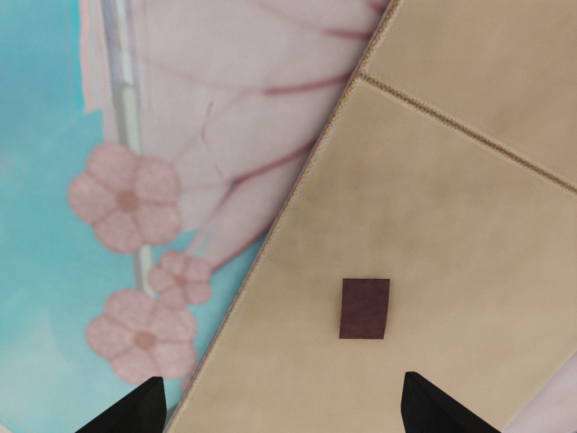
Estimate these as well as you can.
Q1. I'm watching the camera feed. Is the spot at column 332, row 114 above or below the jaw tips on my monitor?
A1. above

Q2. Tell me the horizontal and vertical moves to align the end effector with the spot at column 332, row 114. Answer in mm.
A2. right: 22 and up: 73

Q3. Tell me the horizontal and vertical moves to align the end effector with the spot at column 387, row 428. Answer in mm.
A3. right: 61 and down: 107

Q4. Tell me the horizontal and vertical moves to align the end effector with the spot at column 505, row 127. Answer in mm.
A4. right: 98 and up: 68

